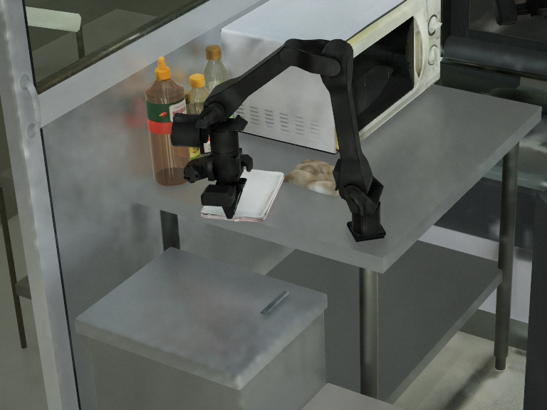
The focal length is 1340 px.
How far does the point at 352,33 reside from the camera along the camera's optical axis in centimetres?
291.2

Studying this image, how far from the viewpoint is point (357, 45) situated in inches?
113.09

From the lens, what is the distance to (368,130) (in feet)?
9.858

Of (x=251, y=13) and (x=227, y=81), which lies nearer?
(x=227, y=81)

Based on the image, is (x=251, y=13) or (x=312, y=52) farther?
(x=251, y=13)

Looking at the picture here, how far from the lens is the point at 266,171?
9.487ft

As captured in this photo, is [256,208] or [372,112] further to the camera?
[372,112]

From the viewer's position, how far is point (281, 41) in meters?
2.905

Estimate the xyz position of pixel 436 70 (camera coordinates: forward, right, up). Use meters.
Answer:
(3.235, 0.393, 0.326)

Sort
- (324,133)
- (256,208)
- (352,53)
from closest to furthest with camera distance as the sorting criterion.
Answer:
(352,53) < (256,208) < (324,133)

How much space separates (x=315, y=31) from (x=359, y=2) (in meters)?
0.194

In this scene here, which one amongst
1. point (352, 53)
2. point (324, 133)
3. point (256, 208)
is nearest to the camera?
point (352, 53)

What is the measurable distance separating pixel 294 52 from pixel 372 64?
0.482 m

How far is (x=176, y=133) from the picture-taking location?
2640 millimetres

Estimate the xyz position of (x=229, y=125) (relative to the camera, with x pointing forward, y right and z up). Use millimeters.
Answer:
(2614, -85, 155)

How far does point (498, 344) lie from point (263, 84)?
1245mm

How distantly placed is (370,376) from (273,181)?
46.4cm

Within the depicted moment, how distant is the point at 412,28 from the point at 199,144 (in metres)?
0.698

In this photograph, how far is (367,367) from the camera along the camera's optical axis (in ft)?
9.106

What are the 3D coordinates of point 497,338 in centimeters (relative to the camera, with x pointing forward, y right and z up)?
(346.4, 57.9, -34.5)

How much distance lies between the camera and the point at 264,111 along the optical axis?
3.013 meters

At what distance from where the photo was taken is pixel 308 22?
2.987m

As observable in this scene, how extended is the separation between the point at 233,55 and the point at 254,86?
450 mm
